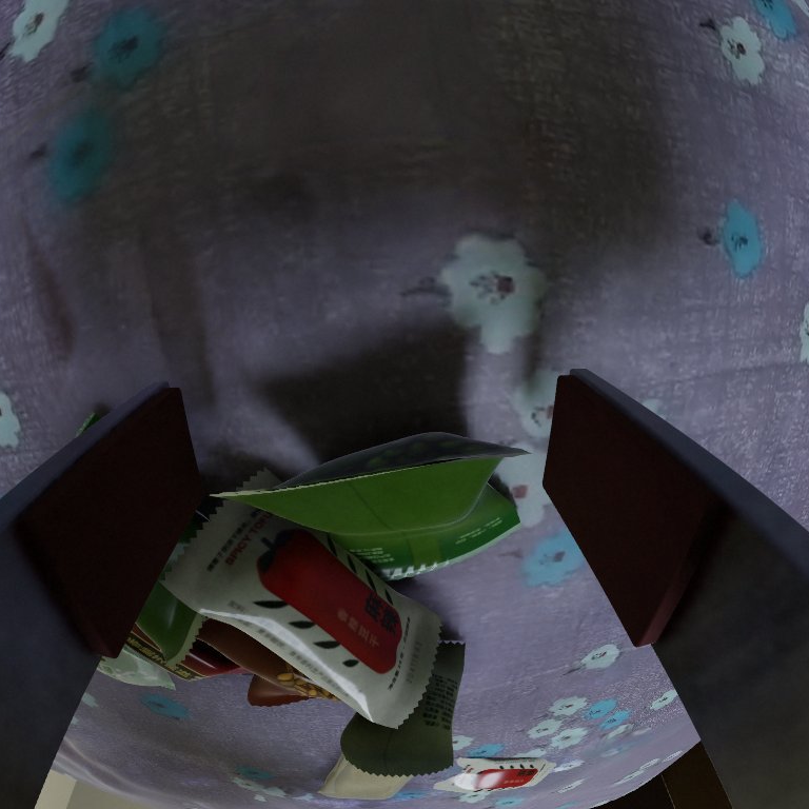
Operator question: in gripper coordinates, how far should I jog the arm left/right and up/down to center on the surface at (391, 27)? right by 0.5 cm, up by 8.3 cm
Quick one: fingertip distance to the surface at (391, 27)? approximately 8.6 cm
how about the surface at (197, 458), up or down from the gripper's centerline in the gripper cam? down
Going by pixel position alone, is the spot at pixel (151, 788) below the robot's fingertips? yes
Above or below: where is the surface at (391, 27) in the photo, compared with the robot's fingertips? above
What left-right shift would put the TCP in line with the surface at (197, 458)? left by 4.4 cm
